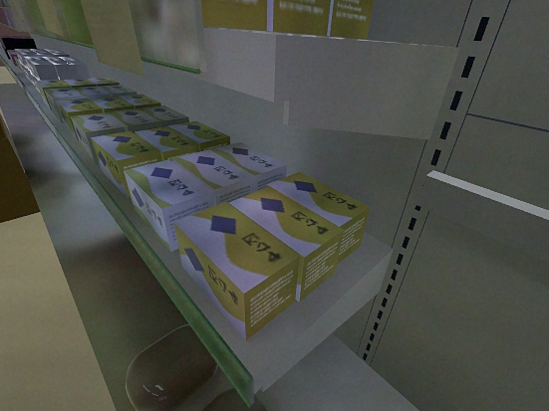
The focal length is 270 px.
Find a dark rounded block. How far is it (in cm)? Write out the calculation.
Pixel: (147, 392)
Opposite edges: (147, 346), (186, 400)
Apparent size = √((186 − 147)² + (400 − 346)²) = 67 px
Real size ≈ 8.8 cm
Depth = focal length × real size / apparent size = 270 × 8.8 / 67 = 35.5 cm
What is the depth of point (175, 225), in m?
0.243
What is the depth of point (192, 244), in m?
0.227
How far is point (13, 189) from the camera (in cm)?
79.8
